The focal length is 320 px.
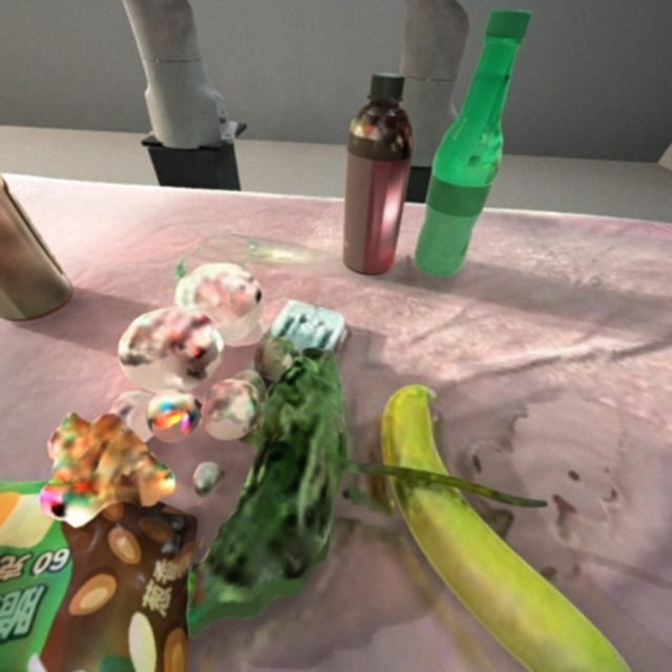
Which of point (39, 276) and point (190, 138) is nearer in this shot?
point (39, 276)

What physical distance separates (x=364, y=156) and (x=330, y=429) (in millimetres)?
244

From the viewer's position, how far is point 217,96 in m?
0.70

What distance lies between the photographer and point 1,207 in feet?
0.84

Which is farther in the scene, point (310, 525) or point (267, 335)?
point (267, 335)

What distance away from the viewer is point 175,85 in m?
0.62

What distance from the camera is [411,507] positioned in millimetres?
187

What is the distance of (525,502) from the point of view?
0.17m

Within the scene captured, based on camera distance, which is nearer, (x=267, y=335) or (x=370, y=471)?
(x=370, y=471)

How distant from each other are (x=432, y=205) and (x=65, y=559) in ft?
1.27

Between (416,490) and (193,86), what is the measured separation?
0.80 metres

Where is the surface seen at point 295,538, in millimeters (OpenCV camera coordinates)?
(-21, 105, 167)

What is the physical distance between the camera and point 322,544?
173mm

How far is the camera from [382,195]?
0.32m

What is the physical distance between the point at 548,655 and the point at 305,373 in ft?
0.60

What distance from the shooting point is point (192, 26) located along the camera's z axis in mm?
593

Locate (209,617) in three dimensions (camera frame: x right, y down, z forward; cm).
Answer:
(-6.1, 13.5, 15.5)

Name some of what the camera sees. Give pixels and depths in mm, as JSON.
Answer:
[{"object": "flower bouquet", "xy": [116, 458], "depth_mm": 175}, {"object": "brown bottle", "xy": [373, 162], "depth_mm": 297}, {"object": "green soda bottle", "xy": [457, 213], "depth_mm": 330}, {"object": "yellow banana", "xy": [473, 576], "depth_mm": 160}]
